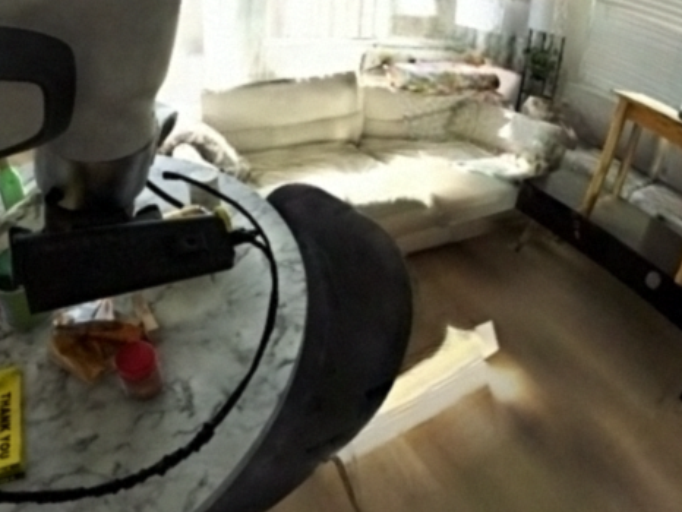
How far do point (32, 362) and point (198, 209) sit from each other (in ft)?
1.02

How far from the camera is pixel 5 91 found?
131 mm

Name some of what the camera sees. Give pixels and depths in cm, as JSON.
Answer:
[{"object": "red lidded jar", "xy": [151, 384], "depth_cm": 38.9}]

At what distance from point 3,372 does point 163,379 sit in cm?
21.1

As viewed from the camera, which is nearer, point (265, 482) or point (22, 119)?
point (22, 119)

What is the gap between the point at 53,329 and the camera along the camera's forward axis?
0.36 meters

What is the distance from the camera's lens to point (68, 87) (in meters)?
0.16

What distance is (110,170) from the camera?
224mm

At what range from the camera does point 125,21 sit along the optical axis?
0.514ft

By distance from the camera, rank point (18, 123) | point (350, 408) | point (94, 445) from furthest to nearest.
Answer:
point (350, 408) > point (94, 445) > point (18, 123)

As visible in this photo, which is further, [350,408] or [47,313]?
[350,408]

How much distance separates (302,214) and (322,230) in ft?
0.18

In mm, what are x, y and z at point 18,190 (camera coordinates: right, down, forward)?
(-583, -124, 607)

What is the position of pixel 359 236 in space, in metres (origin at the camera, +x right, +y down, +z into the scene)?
(0.028, -0.030, 0.639)

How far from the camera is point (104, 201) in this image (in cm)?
24.1

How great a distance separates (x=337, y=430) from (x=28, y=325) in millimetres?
521

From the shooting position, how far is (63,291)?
210 mm

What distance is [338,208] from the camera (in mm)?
669
